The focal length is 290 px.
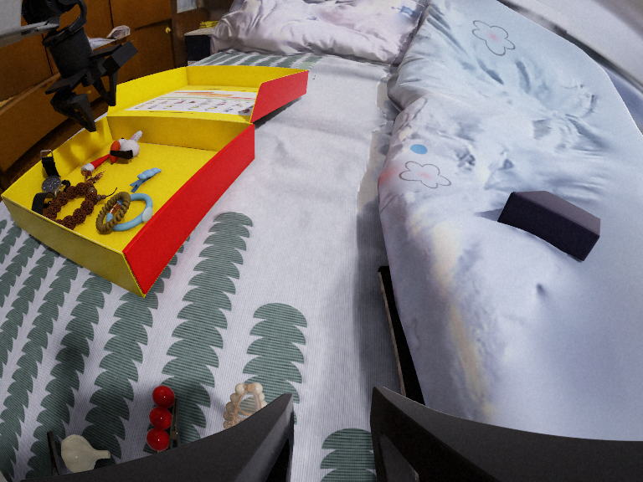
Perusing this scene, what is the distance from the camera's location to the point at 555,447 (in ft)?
0.064

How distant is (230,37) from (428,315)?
1121mm

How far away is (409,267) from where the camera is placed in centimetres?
23.0

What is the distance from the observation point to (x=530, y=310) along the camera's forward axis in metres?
0.155

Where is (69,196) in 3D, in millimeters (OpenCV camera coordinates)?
(-368, -65, 302)

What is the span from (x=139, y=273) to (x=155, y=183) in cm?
18.6

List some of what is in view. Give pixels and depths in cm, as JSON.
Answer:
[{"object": "light blue bangle", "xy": [131, 223], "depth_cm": 27.9}, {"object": "brown beaded bracelet", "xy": [90, 192], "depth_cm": 29.8}, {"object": "dark purple block", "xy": [577, 223], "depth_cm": 19.6}, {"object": "white rabbit hair clip", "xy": [132, 151], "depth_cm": 37.5}, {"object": "garlic hair clip", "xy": [79, 453], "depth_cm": 11.3}, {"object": "black strap wristwatch", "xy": [56, 184], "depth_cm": 31.6}]

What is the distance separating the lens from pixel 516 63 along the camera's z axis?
0.727m

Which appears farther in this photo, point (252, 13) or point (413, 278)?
point (252, 13)

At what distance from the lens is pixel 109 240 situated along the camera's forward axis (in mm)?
269

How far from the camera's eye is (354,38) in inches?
31.05

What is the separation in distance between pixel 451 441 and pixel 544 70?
1235 millimetres

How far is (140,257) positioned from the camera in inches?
8.35

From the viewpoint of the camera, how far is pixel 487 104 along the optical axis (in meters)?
0.514

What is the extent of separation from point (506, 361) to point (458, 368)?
0.033 metres

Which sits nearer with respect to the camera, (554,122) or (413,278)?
(413,278)

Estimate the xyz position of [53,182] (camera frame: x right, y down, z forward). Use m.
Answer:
(-0.437, -0.096, 0.314)

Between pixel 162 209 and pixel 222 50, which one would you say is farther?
pixel 222 50
